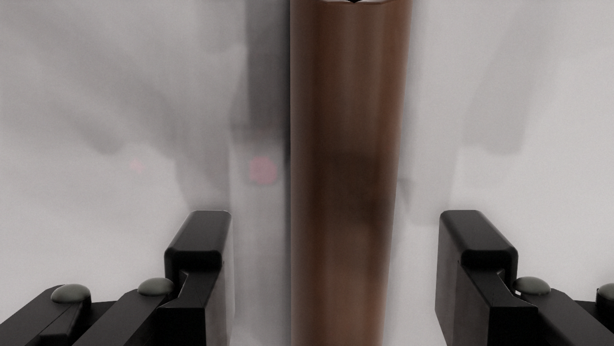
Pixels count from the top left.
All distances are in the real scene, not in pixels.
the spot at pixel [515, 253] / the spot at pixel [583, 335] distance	1.9 cm
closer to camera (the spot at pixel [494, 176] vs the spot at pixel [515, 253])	The spot at pixel [515, 253]
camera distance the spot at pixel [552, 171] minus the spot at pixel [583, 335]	4.7 cm
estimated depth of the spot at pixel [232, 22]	10.3 cm
